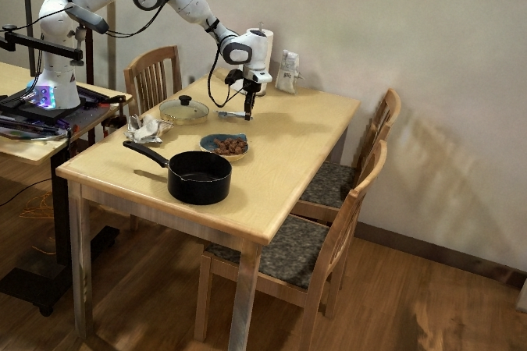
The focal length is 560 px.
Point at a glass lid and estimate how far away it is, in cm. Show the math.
Pixel: (178, 109)
Edge pixels: (159, 110), (209, 110)
Size in the image = 209 − 159 = 50 px
Real size ≈ 20.5 cm
Depth = focal length × real size / size in the image = 560 × 20.5 / 50 = 229.6 cm
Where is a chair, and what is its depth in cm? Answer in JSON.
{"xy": [146, 58], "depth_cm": 265.0}
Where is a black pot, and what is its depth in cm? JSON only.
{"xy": [204, 172], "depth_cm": 190.2}
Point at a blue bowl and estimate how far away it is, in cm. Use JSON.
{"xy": [208, 142], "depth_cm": 210.6}
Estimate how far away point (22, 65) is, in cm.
346.0
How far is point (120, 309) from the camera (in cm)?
241.0
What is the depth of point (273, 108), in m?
2.500
